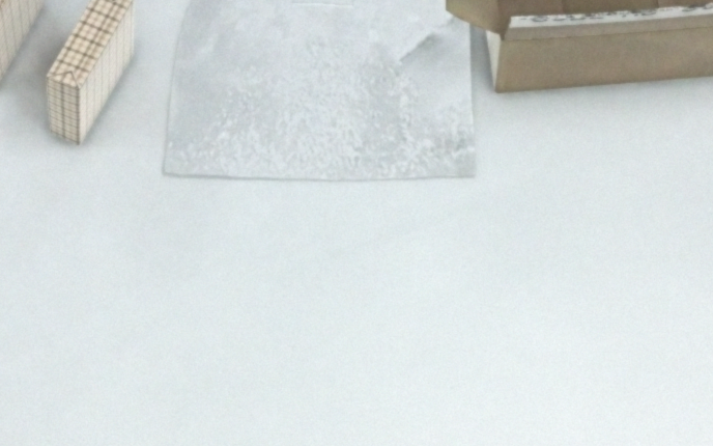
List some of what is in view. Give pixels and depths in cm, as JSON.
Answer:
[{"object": "clear plastic packaging", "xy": [398, 87], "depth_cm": 353.7}]

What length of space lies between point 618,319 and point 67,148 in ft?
1.609

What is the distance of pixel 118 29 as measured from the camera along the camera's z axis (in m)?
3.452

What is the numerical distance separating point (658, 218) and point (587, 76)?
0.455 ft

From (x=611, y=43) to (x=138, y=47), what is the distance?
0.412m

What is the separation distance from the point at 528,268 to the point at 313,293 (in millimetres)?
182

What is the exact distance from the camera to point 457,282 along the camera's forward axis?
3.463 meters

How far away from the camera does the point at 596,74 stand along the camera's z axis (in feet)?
11.560

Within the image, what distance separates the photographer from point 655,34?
346.3 cm

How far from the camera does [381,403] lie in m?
3.412

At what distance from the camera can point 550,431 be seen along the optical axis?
11.171 ft

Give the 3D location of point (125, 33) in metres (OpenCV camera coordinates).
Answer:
(-0.195, -0.160, 3.484)

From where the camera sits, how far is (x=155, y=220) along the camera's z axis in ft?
11.421

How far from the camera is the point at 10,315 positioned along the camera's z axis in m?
3.439

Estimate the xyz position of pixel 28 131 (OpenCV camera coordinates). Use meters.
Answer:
(-0.280, -0.078, 3.515)
